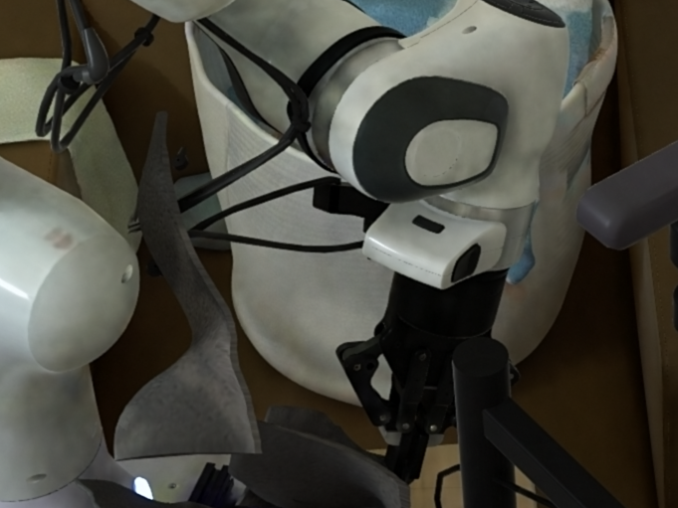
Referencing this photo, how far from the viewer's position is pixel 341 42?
155.3 cm

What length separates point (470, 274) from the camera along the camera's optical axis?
1.607 m

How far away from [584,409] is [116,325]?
3.237 ft

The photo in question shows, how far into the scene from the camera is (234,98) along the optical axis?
7.953 feet

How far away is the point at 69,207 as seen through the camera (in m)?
1.511

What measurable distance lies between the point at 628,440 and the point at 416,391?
0.739 m

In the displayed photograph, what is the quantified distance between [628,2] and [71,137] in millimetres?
1171

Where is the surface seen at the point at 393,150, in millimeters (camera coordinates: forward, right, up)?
(1520, 34, 64)

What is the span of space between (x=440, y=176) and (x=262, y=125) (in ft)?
2.883

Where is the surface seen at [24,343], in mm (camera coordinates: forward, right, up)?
(1490, -191, -54)

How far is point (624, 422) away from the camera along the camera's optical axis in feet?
7.896

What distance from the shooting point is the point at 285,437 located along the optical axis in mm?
1599

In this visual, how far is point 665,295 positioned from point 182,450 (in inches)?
31.13

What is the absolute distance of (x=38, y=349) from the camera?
4.893 ft

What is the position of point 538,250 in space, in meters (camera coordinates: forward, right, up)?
(2.317, 0.187, 0.004)

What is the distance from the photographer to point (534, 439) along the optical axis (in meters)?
1.461

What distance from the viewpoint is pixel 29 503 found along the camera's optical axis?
1.661m
